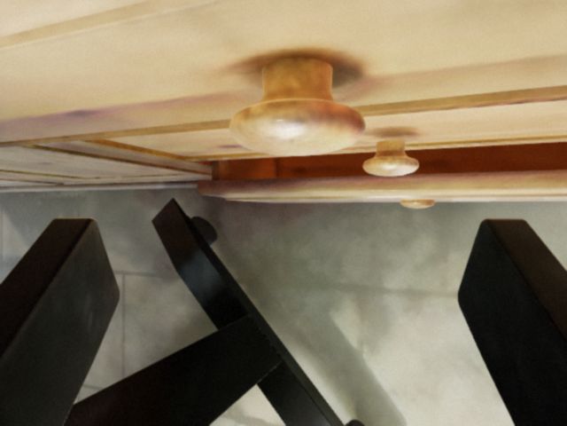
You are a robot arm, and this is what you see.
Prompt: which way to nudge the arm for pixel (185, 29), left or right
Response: Left, no doubt.

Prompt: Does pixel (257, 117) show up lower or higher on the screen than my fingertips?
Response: In the 2D image, pixel (257, 117) appears higher than the fingertips.

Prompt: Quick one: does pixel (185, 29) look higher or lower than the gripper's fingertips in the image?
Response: In the image, pixel (185, 29) appears higher than the gripper's fingertips.

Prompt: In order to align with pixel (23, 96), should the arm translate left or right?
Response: Hmm, left.

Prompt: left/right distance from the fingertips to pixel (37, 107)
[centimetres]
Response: Should be 10.6 cm left.

